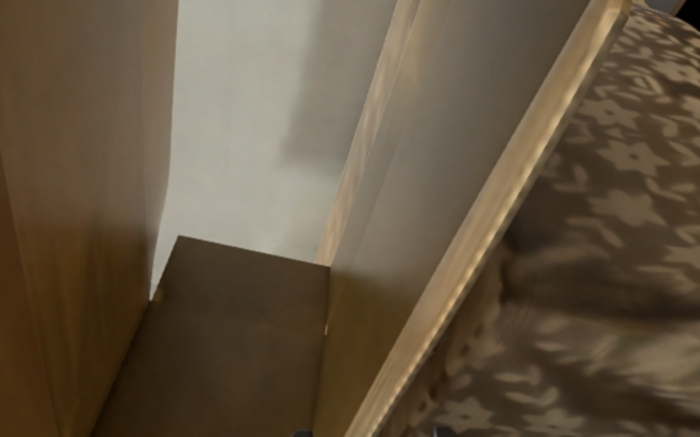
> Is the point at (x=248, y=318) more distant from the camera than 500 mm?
yes
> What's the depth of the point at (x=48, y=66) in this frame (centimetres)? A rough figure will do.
29 cm
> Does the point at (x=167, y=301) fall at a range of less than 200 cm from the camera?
yes
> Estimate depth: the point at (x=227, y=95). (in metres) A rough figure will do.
0.78 m
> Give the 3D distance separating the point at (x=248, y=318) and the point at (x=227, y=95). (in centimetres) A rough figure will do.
30 cm
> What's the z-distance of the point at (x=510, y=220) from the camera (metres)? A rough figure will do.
0.14 m
